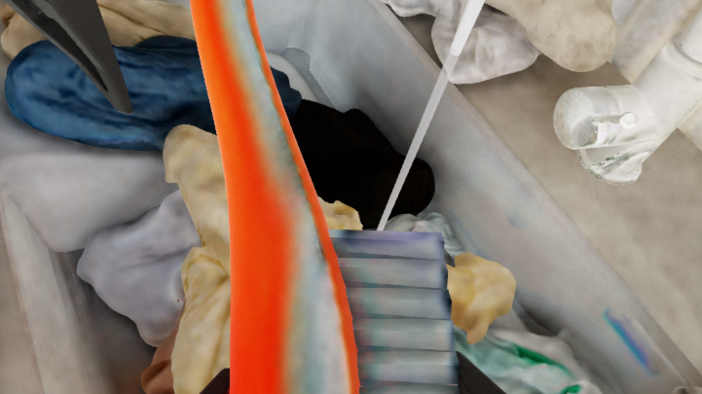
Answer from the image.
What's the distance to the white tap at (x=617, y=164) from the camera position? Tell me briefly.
That's 0.384 meters.
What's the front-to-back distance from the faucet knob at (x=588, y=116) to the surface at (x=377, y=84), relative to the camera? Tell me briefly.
0.187 meters more distance.
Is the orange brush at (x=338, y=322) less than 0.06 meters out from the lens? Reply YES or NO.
NO
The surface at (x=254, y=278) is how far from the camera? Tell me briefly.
Depth: 0.096 meters.
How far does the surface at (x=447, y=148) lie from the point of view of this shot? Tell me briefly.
The surface at (x=447, y=148) sits about 0.462 meters away.
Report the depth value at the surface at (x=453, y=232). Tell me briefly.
Roughly 0.486 meters.
